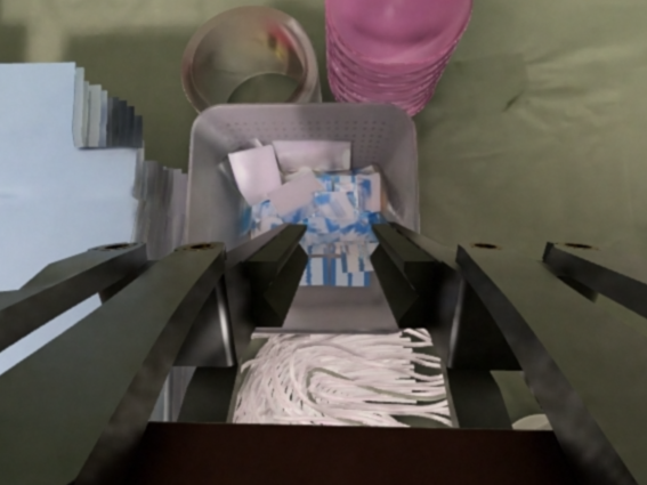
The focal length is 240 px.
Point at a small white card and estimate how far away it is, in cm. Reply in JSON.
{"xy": [245, 168], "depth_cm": 17.3}
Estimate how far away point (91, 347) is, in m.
0.02
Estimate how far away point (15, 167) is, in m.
0.12
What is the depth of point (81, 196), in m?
0.11
